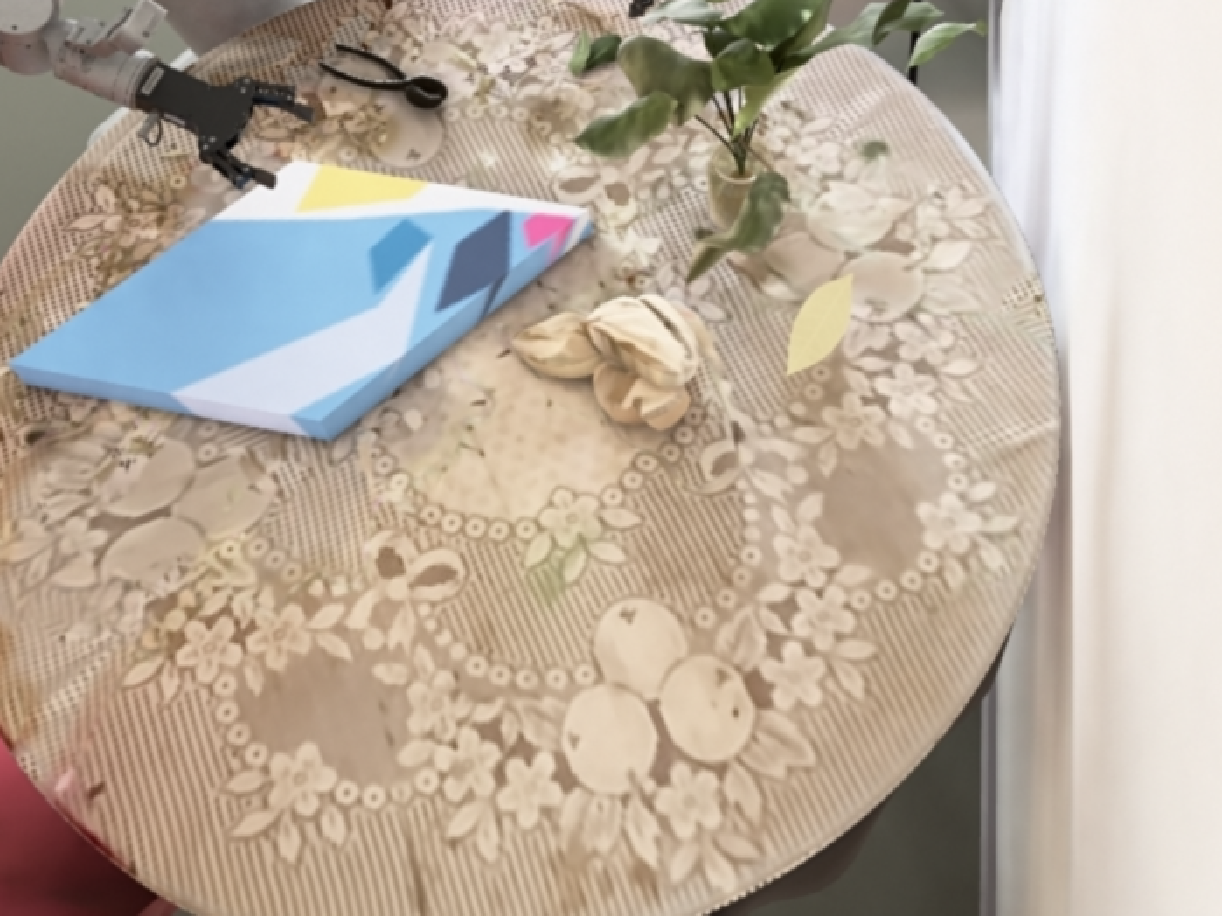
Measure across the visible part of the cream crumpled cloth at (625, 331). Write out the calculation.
Real size ~ 10.8 cm
Opposite edges: (593, 382), (649, 295)
Size in pixels = sqrt((649 - 593)**2 + (382 - 295)**2) = 103 px
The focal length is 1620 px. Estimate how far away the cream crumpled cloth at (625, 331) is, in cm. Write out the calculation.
Depth = focal length * real size / size in pixels = 1620 * 10.8 / 103 = 169.9 cm
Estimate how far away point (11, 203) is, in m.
2.758
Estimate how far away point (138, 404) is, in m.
1.649
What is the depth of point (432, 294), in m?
1.668
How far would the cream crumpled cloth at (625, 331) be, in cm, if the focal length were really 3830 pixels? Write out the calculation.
Depth = focal length * real size / size in pixels = 3830 * 10.8 / 103 = 401.6 cm
